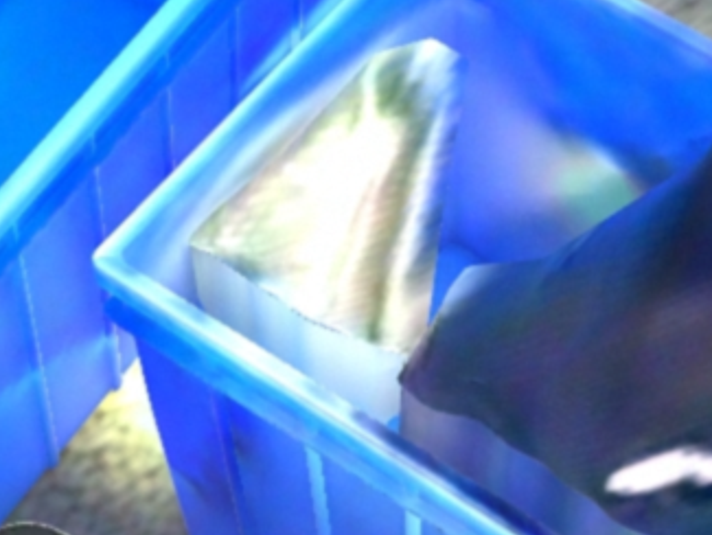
Input: What's the camera depth reading for the point at [673, 426]? Reply in plain English.
Output: Depth: 235 centimetres.
Input: Identify whichever of the point at [217, 82] and the point at [465, 380] lies farther from the camera. Reply in plain English.
Output: The point at [217, 82] is deeper.
Input: What depth would a depth sensor at the camera report for the dark clothes at pixel [605, 358]? Reply in plain English.
Output: That's 238 centimetres.
Input: camera to the point at [42, 40] distance pls
Reply in plain English.
Output: I'd say 330 centimetres.
